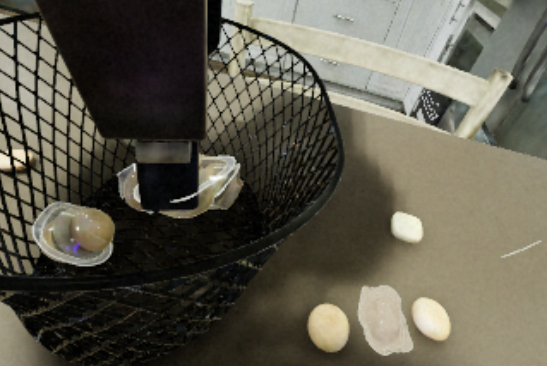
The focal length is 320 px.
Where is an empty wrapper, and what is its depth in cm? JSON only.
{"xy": [381, 308], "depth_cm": 18.5}
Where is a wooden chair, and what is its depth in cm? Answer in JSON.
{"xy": [477, 97], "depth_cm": 51.7}
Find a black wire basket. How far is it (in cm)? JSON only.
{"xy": [12, 289], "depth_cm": 6.5}
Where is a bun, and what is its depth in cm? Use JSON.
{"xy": [424, 317], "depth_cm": 18.8}
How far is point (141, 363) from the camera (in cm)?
15.2
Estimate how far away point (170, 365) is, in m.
0.154
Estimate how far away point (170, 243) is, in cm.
20.3
